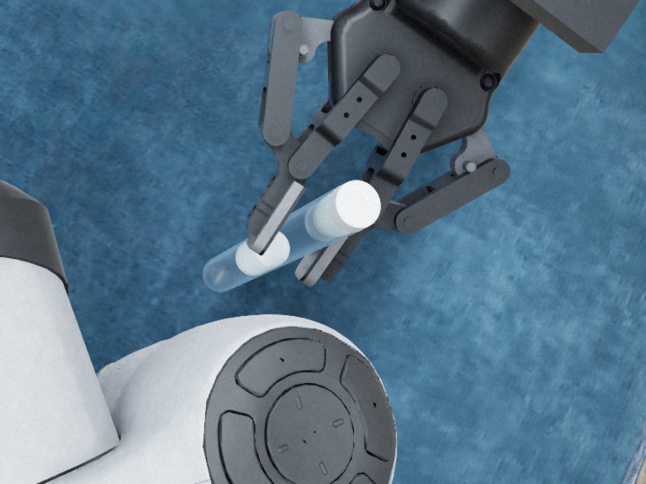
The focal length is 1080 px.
Prompt: What is the range offset of pixel (119, 31) behind pixel (209, 464) in centimetres?
Response: approx. 45.6 cm

Prompt: Tell which is farther away: the transparent tube located at (225, 272) or pixel (489, 27).
Response: the transparent tube located at (225, 272)

Prompt: Pixel (537, 172) is how far from the camera in centimetres?
Response: approx. 88.0 cm

